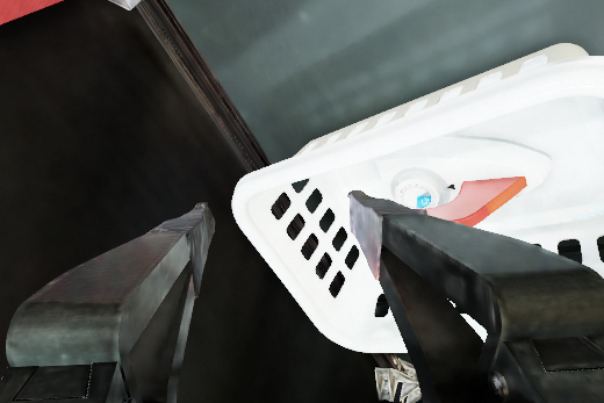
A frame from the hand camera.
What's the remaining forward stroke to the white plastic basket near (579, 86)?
About 0.054 meters.
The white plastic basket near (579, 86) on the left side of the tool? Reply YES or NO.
NO
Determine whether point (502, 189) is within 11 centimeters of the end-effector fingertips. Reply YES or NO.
NO
